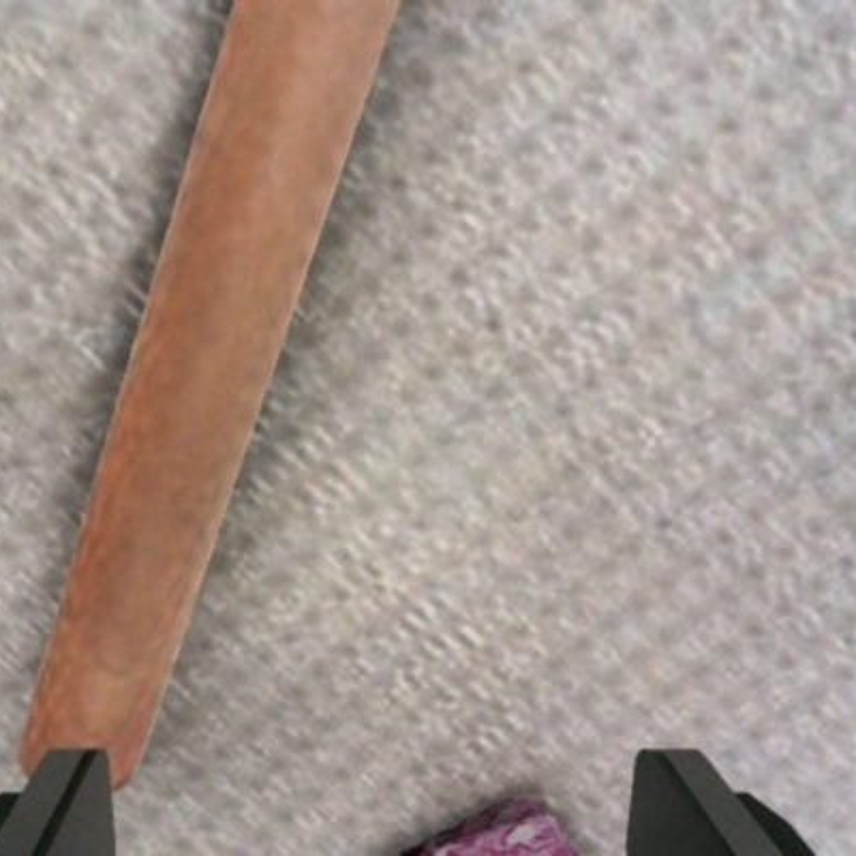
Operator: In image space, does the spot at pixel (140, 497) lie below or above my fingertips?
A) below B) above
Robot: B)
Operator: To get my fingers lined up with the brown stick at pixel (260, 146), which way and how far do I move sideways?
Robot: left by 0.017 metres
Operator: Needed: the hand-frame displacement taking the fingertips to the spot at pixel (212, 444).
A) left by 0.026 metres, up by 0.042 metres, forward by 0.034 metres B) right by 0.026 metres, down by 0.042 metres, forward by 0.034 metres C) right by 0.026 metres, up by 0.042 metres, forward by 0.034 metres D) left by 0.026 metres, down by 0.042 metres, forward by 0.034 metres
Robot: A)
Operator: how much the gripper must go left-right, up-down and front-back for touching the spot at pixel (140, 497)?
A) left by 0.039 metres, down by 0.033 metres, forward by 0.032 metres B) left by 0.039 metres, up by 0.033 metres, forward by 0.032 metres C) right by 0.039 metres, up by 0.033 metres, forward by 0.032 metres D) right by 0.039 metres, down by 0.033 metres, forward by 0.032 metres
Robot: B)
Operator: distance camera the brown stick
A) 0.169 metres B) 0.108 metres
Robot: B)
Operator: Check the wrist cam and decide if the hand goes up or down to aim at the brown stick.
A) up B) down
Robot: A)
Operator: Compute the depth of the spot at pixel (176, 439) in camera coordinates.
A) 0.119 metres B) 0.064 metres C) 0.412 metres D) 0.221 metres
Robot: A)
